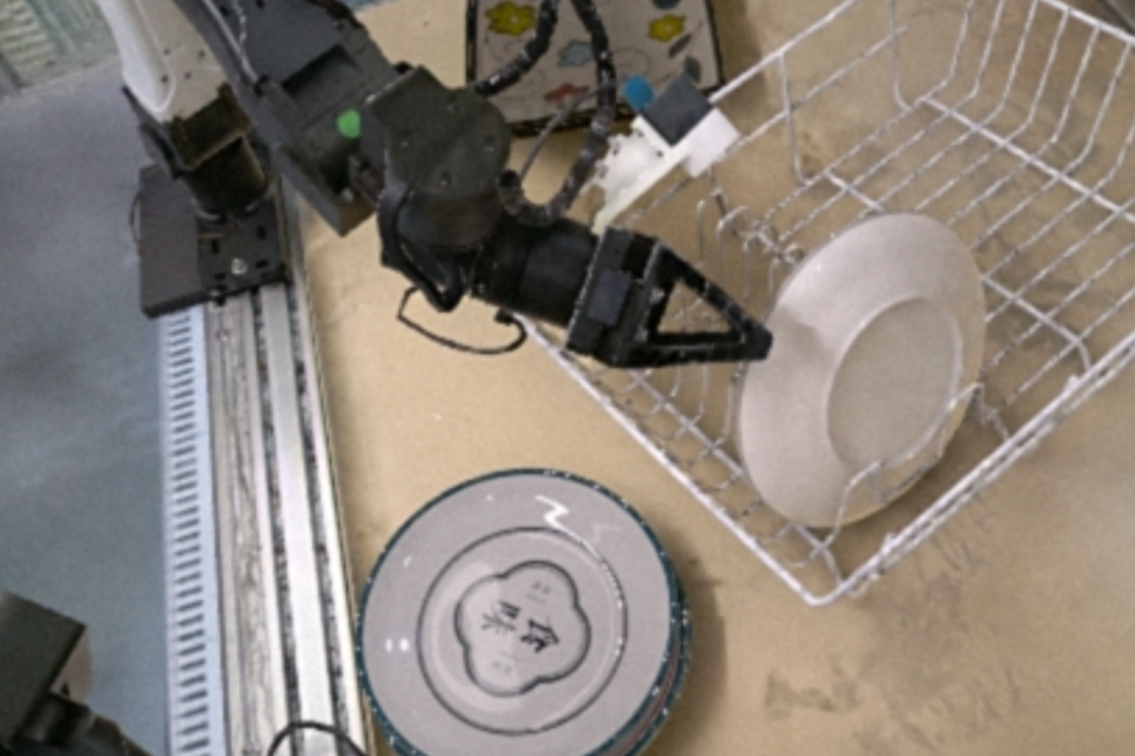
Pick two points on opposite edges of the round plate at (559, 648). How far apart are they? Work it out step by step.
True size ≈ 19.8 cm
Edges: (357, 627), (676, 627)
Size in the image = 676 - 357 = 319 px
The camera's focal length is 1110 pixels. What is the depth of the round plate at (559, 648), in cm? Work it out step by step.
Depth = focal length · true size / size in the image = 1110 · 19.8 / 319 = 68.9 cm
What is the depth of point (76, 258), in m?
1.000
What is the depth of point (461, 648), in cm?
69.0
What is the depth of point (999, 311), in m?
0.751
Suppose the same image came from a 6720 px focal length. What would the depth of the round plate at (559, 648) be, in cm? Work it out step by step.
Depth = focal length · true size / size in the image = 6720 · 19.8 / 319 = 417.1 cm
